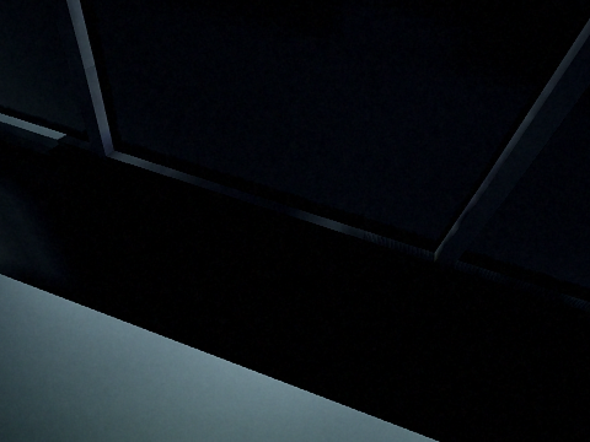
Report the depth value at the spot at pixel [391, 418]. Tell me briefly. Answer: The camera is 153 centimetres from the spot at pixel [391, 418].
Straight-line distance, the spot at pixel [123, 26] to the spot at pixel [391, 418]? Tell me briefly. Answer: I get 174 centimetres.
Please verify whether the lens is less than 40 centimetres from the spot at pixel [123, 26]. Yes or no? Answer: No.
